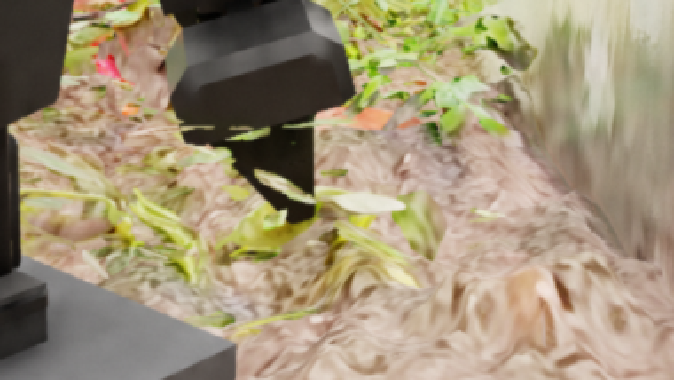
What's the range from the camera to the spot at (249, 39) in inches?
About 18.0 inches.
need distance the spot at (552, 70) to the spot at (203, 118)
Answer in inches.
My estimate is 9.4 inches.
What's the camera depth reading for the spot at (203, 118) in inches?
17.9 inches, roughly.
